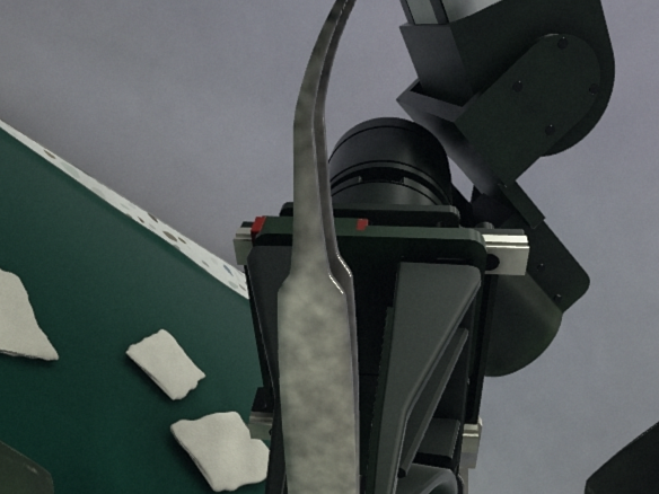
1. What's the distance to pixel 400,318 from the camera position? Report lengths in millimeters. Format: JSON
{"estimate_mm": 135}
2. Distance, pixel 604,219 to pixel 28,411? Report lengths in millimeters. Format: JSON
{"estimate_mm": 517}
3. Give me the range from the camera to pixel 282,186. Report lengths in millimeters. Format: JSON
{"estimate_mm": 780}
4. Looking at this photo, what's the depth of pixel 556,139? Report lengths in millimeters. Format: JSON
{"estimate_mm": 230}
